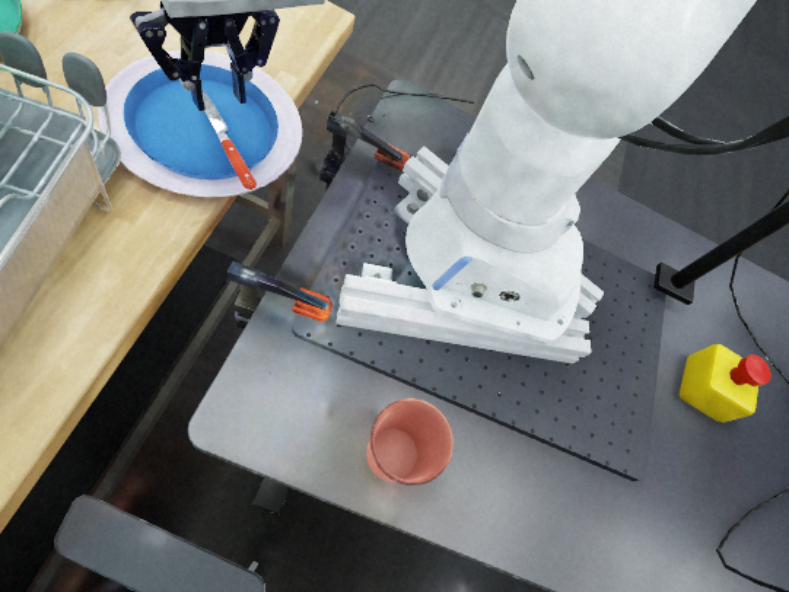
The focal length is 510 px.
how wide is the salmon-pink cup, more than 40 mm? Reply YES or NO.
YES.

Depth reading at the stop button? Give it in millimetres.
658

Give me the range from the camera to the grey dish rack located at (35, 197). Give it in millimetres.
555

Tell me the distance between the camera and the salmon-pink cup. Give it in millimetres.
543

